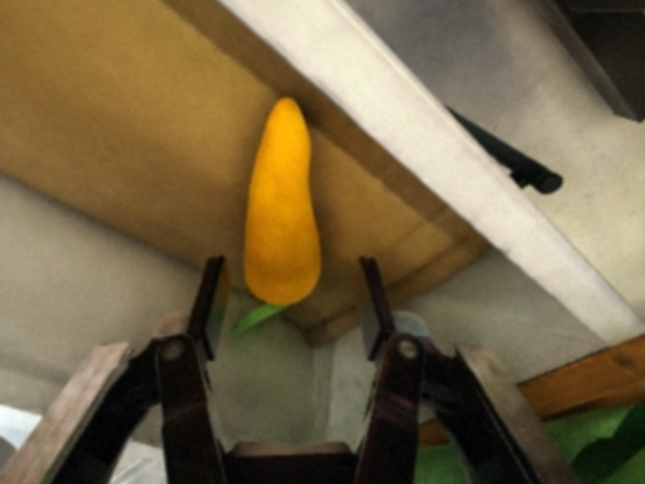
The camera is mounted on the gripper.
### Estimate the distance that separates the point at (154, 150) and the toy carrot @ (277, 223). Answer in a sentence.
I get 70mm.

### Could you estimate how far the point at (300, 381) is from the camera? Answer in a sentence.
The camera is 205mm from the point at (300, 381).

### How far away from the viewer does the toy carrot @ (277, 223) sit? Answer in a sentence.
The depth is 127mm.

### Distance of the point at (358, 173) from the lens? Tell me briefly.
Depth: 141mm.

